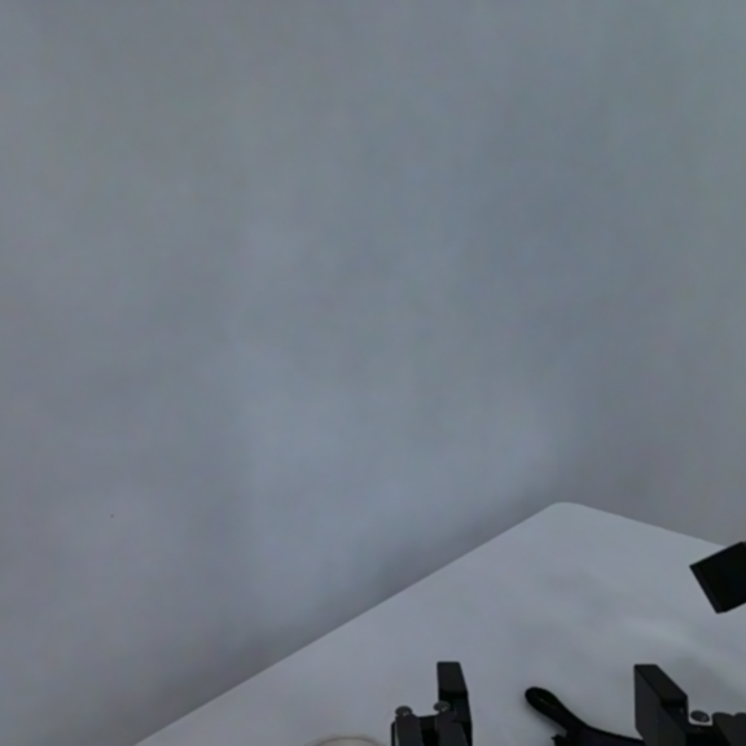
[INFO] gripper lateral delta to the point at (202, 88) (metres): 0.17 left
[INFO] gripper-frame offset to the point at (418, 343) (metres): 0.03 left; 0.15 up; 0.38 forward
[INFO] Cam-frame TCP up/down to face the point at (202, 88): up
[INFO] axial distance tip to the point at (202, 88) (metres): 0.18
